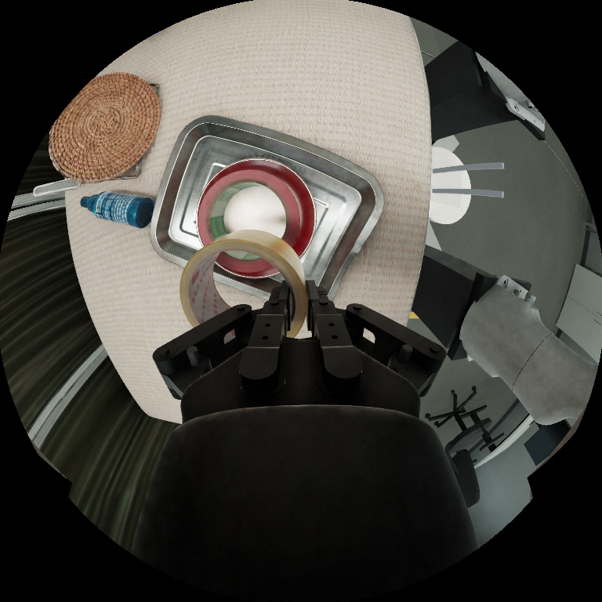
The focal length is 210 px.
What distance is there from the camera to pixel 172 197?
0.662ft

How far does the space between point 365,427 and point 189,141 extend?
0.940ft

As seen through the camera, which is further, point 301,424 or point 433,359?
point 433,359

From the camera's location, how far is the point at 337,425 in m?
0.025

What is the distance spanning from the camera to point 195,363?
7.8cm

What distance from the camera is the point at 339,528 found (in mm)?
12

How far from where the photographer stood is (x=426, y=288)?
1.331 feet

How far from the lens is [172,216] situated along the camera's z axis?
216 mm

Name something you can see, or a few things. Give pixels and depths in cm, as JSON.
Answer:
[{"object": "clear tape roll", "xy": [259, 243], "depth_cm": 12.3}, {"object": "red tape roll", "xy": [242, 179], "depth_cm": 16.5}, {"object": "brown woven round mat", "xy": [134, 135], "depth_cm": 14.2}, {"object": "blue bottle", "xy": [120, 208], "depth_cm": 17.2}]

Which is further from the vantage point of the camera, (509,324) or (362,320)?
(509,324)

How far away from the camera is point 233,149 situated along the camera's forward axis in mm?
187

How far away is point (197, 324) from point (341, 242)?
0.588 ft

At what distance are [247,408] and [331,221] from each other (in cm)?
23.1

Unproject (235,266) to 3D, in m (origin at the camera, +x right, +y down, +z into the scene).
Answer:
(-0.065, -0.034, 0.201)

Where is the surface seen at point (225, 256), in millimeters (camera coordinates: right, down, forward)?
(-75, -44, 197)

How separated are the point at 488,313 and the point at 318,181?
1.050 feet

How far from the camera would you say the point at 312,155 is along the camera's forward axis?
0.609ft

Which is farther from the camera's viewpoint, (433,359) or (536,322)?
(536,322)
